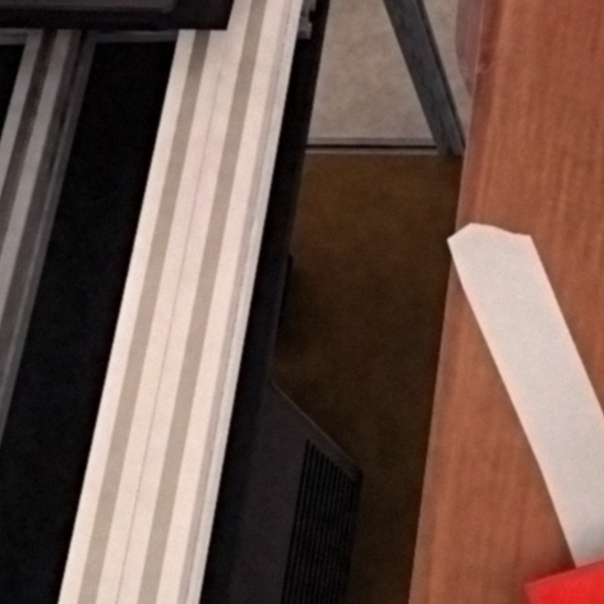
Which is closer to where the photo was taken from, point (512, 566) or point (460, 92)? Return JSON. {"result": "point (512, 566)"}
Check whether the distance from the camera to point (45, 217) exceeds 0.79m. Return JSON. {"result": false}
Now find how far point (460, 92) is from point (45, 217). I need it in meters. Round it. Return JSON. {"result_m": 0.78}
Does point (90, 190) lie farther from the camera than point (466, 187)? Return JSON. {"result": true}
